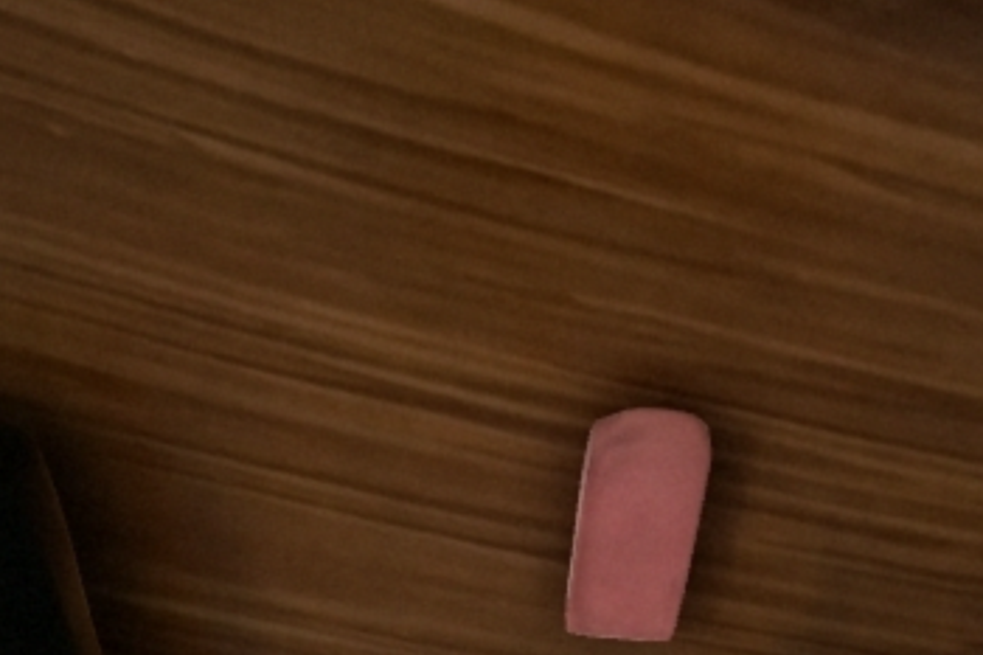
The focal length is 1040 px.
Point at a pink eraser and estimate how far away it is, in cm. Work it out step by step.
Location: (633, 597)
Endpoints: (575, 515), (696, 532)
Size in pixels = sqrt((696 - 575)^2 + (532 - 515)^2) = 122 px
Actual size ≈ 2.1 cm
Depth = focal length * actual size / size in pixels = 1040 * 2.1 / 122 = 17.9 cm
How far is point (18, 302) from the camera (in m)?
0.17
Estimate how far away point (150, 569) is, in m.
0.20
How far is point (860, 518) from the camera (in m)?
0.19
